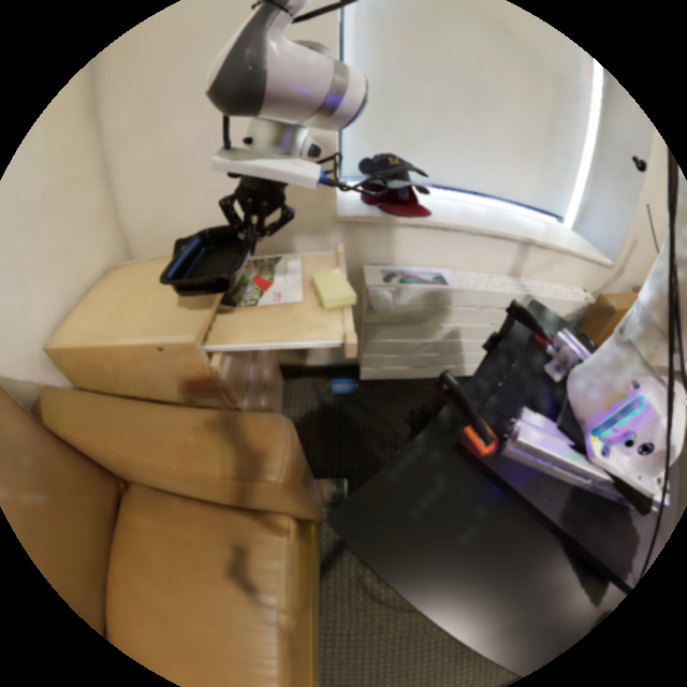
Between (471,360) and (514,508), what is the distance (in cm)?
84.8

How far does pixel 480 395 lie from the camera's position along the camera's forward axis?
1.030 feet

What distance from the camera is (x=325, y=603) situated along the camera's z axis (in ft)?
1.850

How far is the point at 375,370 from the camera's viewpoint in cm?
100.6

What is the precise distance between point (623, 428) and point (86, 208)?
1.240m

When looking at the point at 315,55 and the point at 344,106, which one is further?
the point at 344,106

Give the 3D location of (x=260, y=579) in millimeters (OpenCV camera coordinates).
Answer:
(-165, 467, 351)

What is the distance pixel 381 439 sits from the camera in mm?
1030

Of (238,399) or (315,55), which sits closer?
(315,55)

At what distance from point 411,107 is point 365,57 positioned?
27.6 cm

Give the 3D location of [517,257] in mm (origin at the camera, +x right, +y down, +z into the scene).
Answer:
(635, -315, 771)

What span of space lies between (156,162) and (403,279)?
86.0cm

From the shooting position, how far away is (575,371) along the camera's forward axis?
9.32 inches

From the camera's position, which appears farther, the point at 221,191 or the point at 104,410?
the point at 221,191

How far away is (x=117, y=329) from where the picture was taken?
0.413 m

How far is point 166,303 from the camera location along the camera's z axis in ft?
1.540

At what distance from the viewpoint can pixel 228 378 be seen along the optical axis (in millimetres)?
484

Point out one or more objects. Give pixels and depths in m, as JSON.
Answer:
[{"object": "dark navy cap", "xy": [388, 163], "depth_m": 0.659}, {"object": "open wooden drawer", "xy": [282, 320], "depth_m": 0.483}]
